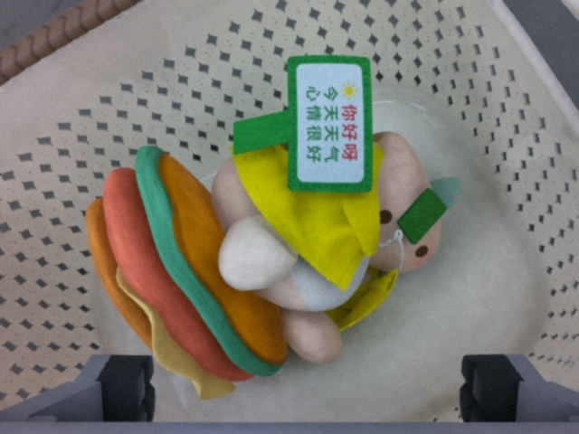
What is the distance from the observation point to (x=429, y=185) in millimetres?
317

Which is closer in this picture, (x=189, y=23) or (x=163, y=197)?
(x=163, y=197)

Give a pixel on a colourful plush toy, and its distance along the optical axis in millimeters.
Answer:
[194,249], 262 millimeters

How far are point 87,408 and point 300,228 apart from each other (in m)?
0.143

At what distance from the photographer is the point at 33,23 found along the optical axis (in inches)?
19.10

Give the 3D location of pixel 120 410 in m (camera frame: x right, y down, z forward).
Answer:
(-0.038, 0.044, 0.150)

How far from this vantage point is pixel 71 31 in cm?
27.6

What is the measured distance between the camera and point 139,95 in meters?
0.332

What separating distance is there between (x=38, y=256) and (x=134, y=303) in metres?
0.121

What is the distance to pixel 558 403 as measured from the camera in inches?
5.47

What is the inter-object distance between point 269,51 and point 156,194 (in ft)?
0.395

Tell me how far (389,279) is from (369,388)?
77mm

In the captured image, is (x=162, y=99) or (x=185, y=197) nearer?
(x=185, y=197)

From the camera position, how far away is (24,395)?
40.8cm

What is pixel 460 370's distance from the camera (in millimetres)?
345

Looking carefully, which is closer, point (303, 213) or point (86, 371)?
point (86, 371)

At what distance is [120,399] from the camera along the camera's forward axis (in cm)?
14.9

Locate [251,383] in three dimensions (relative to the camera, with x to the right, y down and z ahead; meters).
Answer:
(-0.021, 0.094, 0.371)
